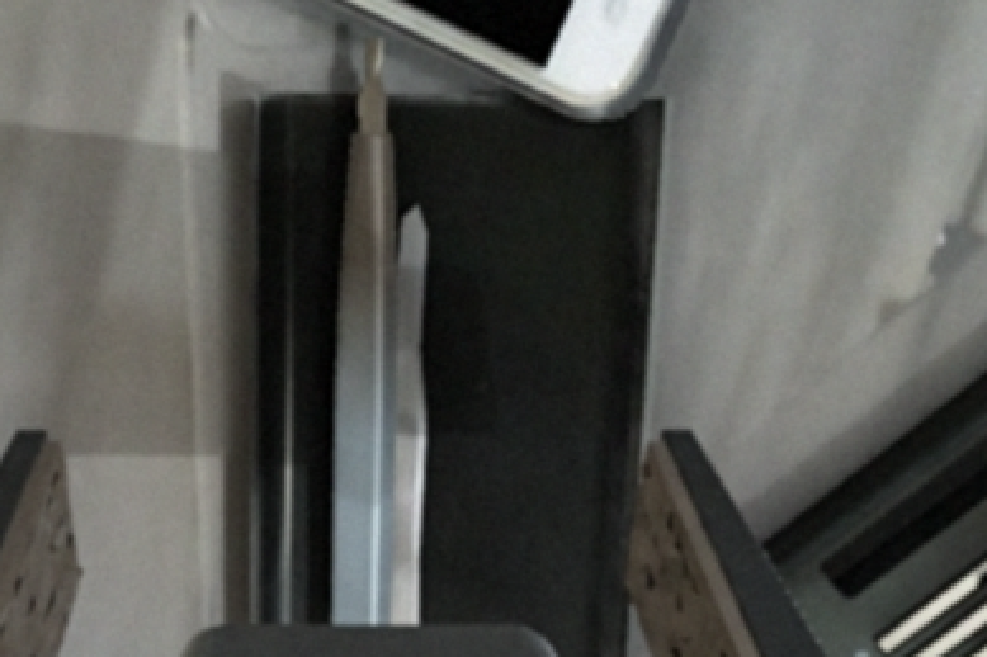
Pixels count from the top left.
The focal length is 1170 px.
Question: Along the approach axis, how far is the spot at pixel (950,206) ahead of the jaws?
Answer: 52 mm.

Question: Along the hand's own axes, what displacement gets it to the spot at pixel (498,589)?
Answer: 26 mm to the right; 39 mm down; 29 mm forward.

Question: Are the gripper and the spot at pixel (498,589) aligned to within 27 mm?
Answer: No.

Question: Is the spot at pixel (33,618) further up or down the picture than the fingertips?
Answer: Down.

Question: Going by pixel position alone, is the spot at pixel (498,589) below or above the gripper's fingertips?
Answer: Below.

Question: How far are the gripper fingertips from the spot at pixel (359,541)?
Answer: 33 mm.

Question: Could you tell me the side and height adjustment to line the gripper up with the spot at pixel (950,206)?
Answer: 100 mm to the right; 25 mm up.

